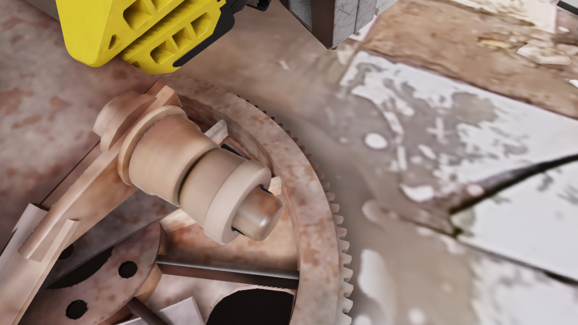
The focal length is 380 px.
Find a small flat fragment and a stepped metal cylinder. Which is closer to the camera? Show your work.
Small flat fragment: pixel (542, 52), depth: about 44.8 cm
Stepped metal cylinder: pixel (203, 195), depth: about 13.7 cm
Depths: 13.7 < 44.8
Closer: stepped metal cylinder
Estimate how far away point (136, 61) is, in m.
0.17
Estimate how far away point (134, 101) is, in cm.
14.5
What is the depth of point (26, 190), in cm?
13.6
